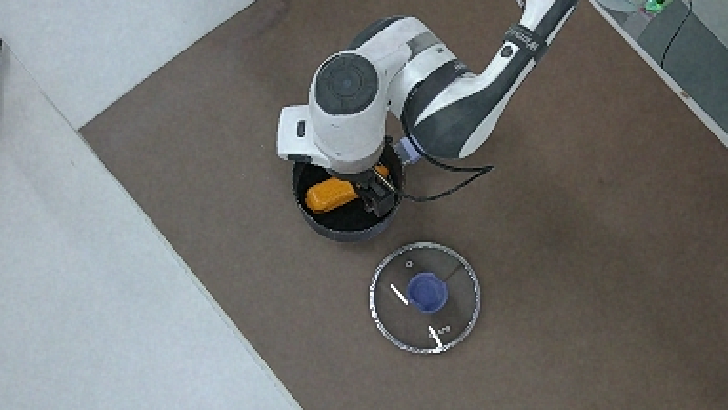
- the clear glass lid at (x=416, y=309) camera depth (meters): 1.43
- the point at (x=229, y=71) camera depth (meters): 1.55
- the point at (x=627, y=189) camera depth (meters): 1.52
